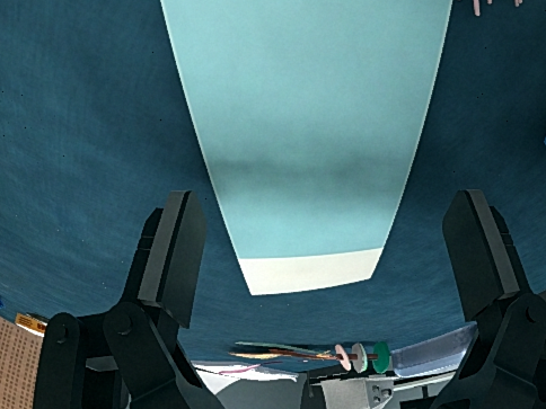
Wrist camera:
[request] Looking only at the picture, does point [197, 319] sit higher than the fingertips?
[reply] No.
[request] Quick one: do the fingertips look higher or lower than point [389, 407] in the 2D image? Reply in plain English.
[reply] The fingertips are higher in the 2D image.
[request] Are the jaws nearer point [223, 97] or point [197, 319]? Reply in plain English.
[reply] It would be point [223, 97].
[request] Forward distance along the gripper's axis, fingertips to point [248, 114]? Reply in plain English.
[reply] 0.8cm.
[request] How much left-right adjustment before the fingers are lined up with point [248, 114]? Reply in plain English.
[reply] Best guess: 2.3cm to the left.
